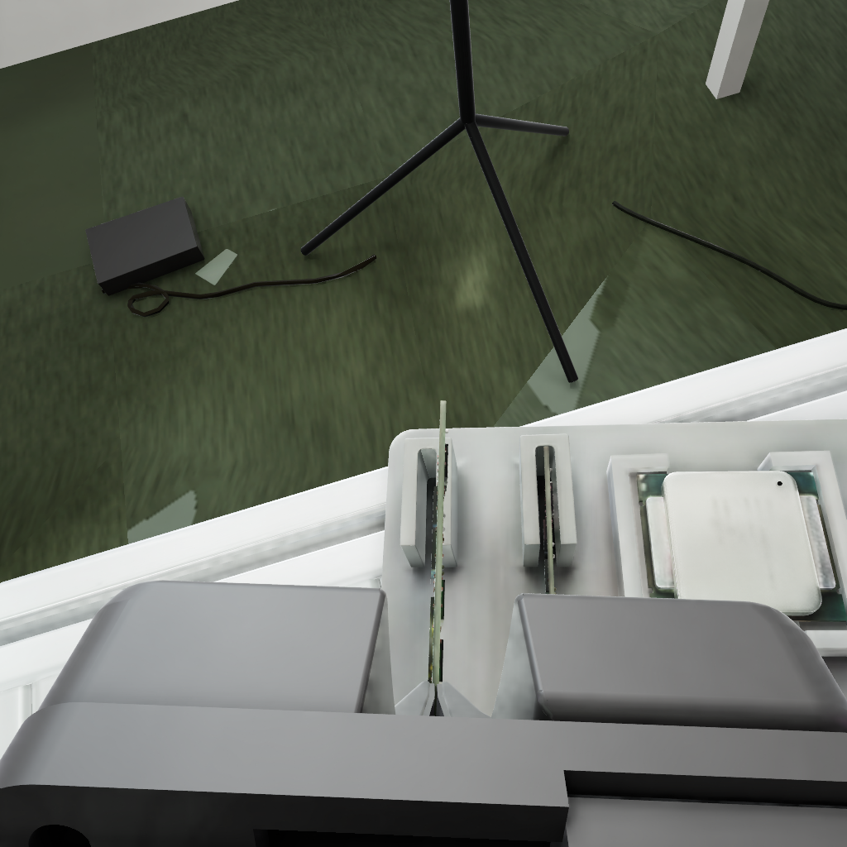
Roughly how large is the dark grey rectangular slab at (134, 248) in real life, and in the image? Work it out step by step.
True size ≈ 21.0 cm
Endpoints: (93, 263), (195, 228)
Size in pixels = √((195 − 93)² + (263 − 228)²) = 108 px
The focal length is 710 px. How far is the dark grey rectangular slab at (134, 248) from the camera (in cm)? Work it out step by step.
Distance from the camera = focal length × true size / size in pixels = 710 × 21.0 / 108 = 138.1 cm
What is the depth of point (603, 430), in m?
0.24
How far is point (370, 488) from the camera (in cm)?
25.2
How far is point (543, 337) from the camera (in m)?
1.25
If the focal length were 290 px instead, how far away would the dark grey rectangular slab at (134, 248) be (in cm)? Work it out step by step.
Distance from the camera = focal length × true size / size in pixels = 290 × 21.0 / 108 = 56.4 cm
